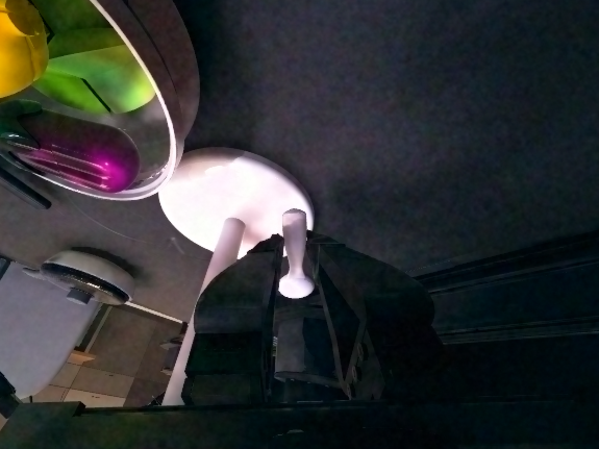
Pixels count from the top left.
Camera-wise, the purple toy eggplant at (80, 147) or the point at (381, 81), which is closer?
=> The purple toy eggplant at (80, 147), it seems.
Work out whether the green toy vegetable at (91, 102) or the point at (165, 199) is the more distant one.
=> I'd go with the point at (165, 199).
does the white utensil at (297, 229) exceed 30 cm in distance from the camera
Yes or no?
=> no
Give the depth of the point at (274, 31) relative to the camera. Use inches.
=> Depth: 5.1 in.
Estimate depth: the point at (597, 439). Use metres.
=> That's 0.056 m.
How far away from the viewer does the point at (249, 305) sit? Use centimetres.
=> That's 7.1 cm.
